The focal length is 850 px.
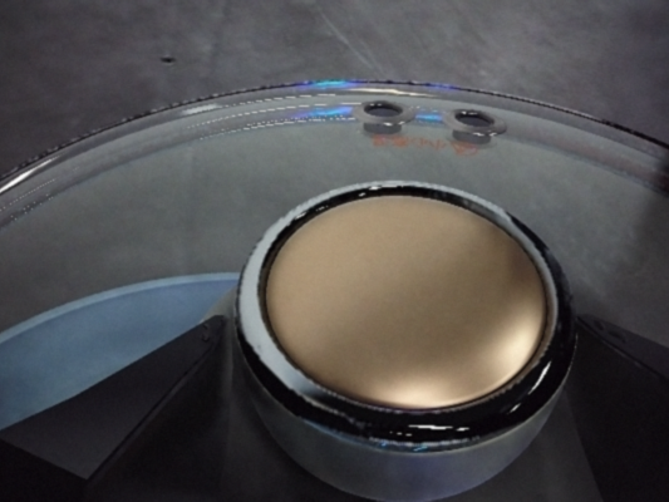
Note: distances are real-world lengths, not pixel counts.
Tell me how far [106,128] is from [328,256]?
0.388ft

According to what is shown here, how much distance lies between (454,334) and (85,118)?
254 mm

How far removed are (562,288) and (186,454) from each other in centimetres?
5.4

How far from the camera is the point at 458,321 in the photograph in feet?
0.347

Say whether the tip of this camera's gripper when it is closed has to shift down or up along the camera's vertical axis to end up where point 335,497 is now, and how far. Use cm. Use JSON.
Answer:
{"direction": "down", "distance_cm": 2.0}

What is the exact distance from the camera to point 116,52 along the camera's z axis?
1.199 feet

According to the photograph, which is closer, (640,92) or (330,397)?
(330,397)

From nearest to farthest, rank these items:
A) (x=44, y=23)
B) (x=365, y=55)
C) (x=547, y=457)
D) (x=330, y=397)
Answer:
(x=330, y=397)
(x=547, y=457)
(x=44, y=23)
(x=365, y=55)

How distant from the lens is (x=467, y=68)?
409 mm

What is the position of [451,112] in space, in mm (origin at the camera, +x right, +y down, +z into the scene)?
(28, -33, 202)

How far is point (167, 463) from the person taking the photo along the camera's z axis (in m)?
0.085

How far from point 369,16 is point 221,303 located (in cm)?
31.9

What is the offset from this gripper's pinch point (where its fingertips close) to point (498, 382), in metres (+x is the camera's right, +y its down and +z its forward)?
(0.011, 0.001, -0.022)

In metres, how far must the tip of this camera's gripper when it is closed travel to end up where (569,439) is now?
0.029

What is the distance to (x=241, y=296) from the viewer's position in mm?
112

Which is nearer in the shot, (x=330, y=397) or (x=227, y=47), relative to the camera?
(x=330, y=397)

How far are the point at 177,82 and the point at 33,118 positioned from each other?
0.064 meters

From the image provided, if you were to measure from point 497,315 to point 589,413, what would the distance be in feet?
0.062

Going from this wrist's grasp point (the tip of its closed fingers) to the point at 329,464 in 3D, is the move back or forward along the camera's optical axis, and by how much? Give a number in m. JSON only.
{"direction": "back", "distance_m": 0.019}

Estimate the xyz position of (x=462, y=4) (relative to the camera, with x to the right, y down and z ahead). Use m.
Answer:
(0.070, -0.135, 0.465)

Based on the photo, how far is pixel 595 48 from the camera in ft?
1.481

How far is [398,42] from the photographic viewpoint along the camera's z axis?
418 mm

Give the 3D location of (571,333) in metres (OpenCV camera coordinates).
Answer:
(0.030, 0.010, 0.108)

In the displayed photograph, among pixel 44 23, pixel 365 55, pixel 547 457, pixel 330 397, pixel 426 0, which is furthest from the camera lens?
pixel 426 0

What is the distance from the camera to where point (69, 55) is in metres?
0.357

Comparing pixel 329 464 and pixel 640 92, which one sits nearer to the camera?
pixel 329 464

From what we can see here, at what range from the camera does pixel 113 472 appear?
0.231 ft
